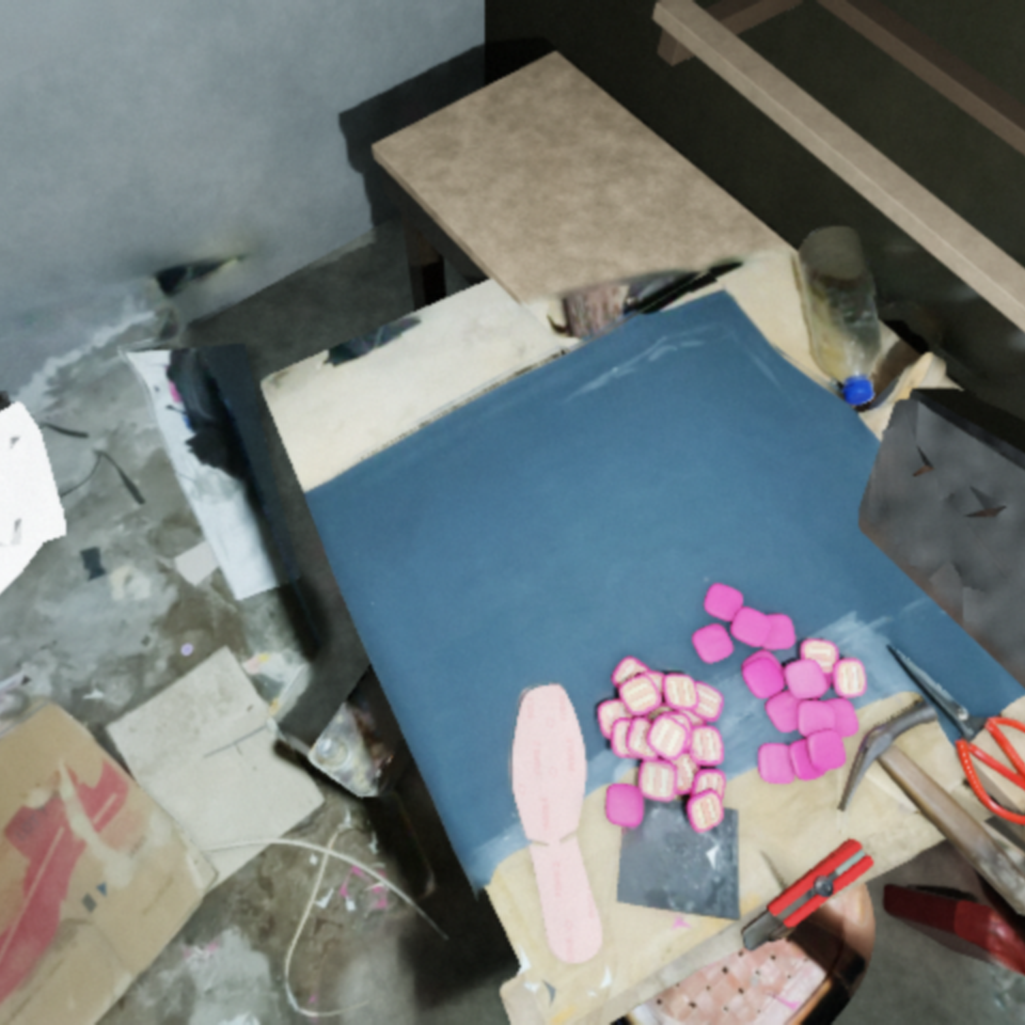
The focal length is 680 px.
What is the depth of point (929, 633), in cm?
75.4
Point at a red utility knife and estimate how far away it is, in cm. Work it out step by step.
Location: (778, 910)
Opposite edges: (745, 945), (862, 850)
Span in the image = √((862 − 745)² + (945 − 850)²) = 151 px
Actual span ≈ 15.3 cm
Distance = focal length × actual span / span in the image = 680 × 15.3 / 151 = 68.9 cm
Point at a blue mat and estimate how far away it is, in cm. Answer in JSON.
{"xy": [569, 566], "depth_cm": 80.9}
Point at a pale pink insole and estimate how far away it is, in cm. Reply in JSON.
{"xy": [571, 910], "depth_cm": 66.8}
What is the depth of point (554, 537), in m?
0.82
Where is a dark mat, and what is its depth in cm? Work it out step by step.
Location: (703, 878)
Opposite edges: (619, 847), (738, 864)
Span in the image = √((738 − 619)² + (864 − 847)²) = 120 px
Actual span ≈ 12.1 cm
Distance = focal length × actual span / span in the image = 680 × 12.1 / 120 = 68.6 cm
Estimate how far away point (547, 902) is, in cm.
67.0
